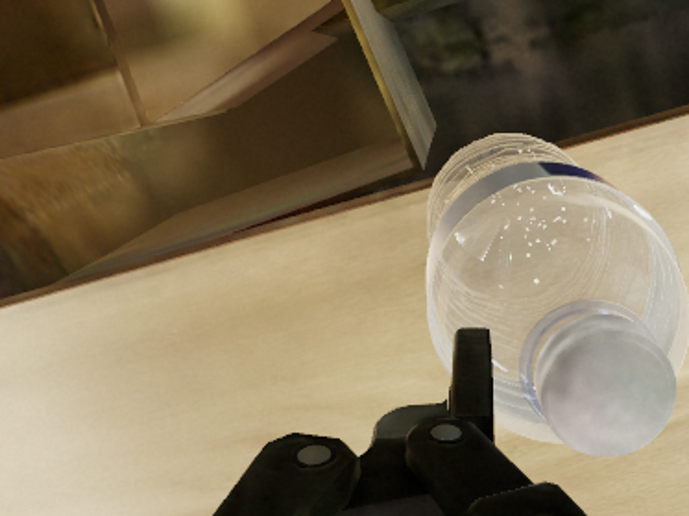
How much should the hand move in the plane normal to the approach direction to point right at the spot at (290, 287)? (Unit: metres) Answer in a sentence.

The in-plane displacement from the gripper axis to the spot at (290, 287) amounts to 0.109 m left and 0.057 m down.

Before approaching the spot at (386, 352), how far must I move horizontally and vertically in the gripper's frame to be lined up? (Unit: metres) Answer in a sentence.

It's 0.069 m left and 0.086 m down in the gripper's frame.

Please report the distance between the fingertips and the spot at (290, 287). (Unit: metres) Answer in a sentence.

The spot at (290, 287) is 0.222 m away.

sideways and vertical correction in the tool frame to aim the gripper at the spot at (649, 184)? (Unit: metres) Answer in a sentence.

You'd move 0.043 m right and 0.013 m down.

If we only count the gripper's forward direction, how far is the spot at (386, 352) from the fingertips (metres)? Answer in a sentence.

The spot at (386, 352) is 0.183 m ahead.

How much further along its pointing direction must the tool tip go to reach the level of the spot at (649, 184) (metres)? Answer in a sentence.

That'd be 0.195 m.

